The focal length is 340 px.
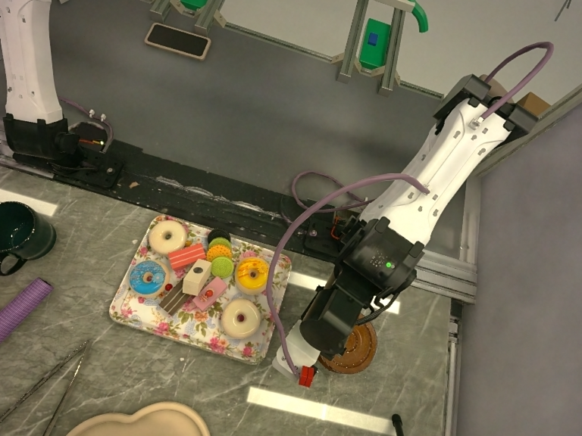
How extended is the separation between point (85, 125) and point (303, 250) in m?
0.555

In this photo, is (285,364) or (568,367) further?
(568,367)

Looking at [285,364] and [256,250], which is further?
[256,250]

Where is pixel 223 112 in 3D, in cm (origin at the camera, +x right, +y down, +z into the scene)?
(-16.2, -25.2, 81.0)

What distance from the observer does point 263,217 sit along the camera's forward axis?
735mm

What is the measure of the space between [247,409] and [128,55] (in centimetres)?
83.1

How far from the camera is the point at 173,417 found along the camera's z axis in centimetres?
58.1

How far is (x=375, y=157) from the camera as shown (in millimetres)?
836

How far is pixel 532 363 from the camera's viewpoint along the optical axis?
1.824ft

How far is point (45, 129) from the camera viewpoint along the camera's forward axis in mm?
551

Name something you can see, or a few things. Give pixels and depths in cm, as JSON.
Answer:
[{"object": "orange cookie", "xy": [221, 249], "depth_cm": 66.3}, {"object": "white donut", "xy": [161, 232], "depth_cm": 66.0}, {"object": "phone", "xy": [165, 38], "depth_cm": 84.6}, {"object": "red striped cake slice", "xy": [188, 258], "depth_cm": 65.1}, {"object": "blue donut", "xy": [145, 266], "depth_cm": 63.3}]

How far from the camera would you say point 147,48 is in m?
0.839

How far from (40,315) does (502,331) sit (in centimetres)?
84.9

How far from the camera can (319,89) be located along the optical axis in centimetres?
88.2

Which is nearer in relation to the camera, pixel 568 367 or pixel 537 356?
pixel 568 367

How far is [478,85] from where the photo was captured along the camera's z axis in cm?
38.9

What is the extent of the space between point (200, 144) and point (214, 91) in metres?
0.154

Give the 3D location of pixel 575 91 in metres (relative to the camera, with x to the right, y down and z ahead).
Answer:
(0.507, -0.226, 0.604)
